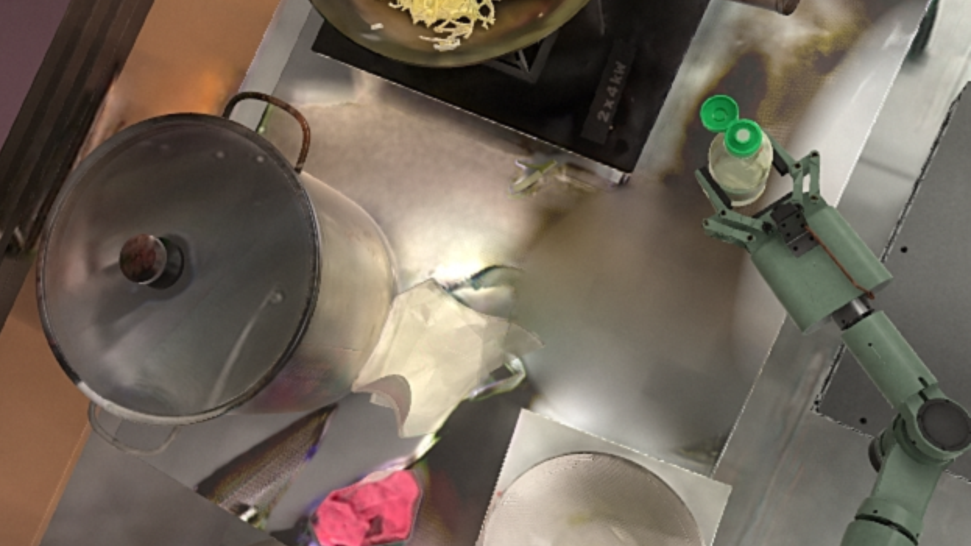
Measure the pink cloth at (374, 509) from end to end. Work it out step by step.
True size: about 14.2 cm
Opposite edges: (313, 529), (422, 495)
Size in pixels = sqrt((422 - 313)^2 + (529 - 495)^2) = 114 px
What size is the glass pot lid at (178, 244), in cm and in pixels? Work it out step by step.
True size: about 31.5 cm
Opposite edges: (178, 112), (178, 427)
Size in pixels = 427 - 112 = 315 px
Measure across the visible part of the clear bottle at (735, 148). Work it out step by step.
True size: about 5.8 cm
Opposite edges: (709, 153), (771, 143)
Size in pixels = sqrt((771 - 709)^2 + (153 - 143)^2) = 63 px
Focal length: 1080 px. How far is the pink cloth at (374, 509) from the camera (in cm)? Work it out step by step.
Distance from the camera = focal length * true size / size in pixels = 1080 * 14.2 / 114 = 134.5 cm
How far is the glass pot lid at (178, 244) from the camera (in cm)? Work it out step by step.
Distance from the camera = focal length * true size / size in pixels = 1080 * 31.5 / 315 = 108.0 cm
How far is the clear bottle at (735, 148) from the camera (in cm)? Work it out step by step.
Distance from the camera = focal length * true size / size in pixels = 1080 * 5.8 / 63 = 99.4 cm
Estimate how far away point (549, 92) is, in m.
1.213
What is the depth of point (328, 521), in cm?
130.4
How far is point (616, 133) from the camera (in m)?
1.184
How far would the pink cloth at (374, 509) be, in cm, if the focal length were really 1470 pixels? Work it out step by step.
Distance from the camera = focal length * true size / size in pixels = 1470 * 14.2 / 114 = 183.1 cm
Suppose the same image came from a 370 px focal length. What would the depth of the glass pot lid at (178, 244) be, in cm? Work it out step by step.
Distance from the camera = focal length * true size / size in pixels = 370 * 31.5 / 315 = 37.0 cm
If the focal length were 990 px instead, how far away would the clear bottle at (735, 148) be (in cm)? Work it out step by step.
Distance from the camera = focal length * true size / size in pixels = 990 * 5.8 / 63 = 91.1 cm
